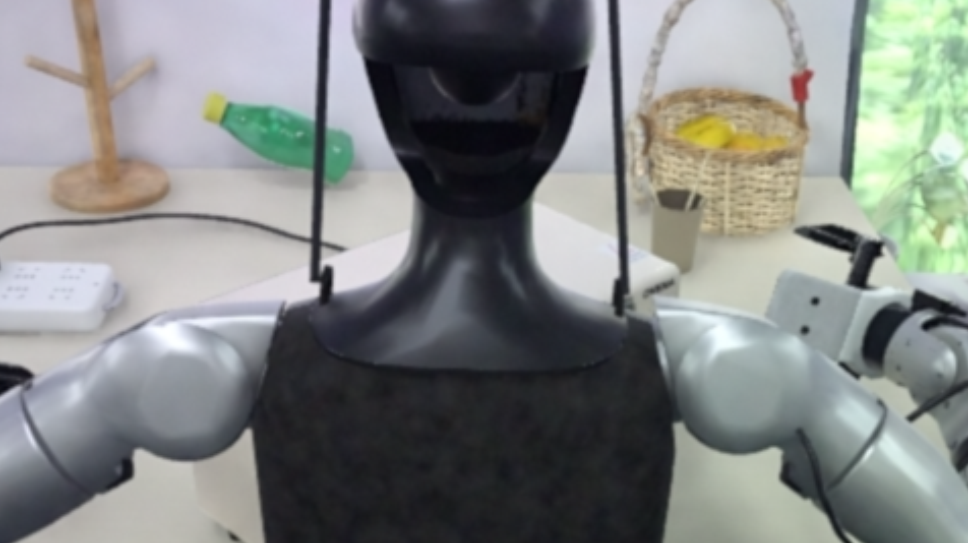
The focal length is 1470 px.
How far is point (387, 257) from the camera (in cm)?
103.5
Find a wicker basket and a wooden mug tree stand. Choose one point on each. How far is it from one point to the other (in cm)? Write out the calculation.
Wicker basket: at (733, 196), depth ≈ 147.7 cm
Wooden mug tree stand: at (137, 179), depth ≈ 153.0 cm
Difference in the image plane ≈ 61.8 cm
Depth difference = 153.0 − 147.7 = 5.3 cm
Total distance = √(difference in the image plane² + depth difference²) = √(61.8² + 5.3²) = 62.0 cm
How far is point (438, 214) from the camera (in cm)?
68.5
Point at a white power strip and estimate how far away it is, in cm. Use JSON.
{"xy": [86, 295], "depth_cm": 128.5}
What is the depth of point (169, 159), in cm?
159.0
